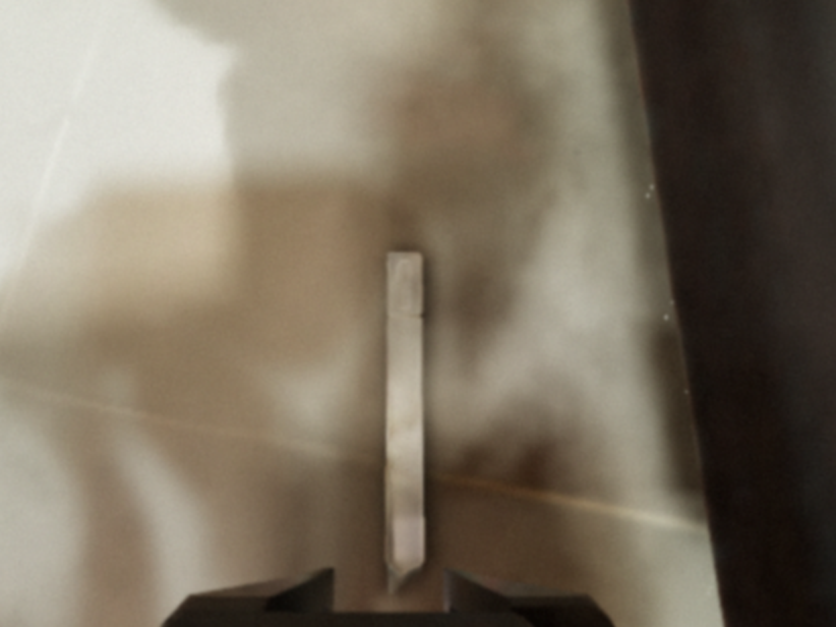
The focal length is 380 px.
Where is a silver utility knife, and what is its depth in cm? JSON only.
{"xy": [401, 294], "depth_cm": 19.8}
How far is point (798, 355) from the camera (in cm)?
9.9
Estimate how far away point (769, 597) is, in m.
0.108
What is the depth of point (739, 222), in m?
0.112
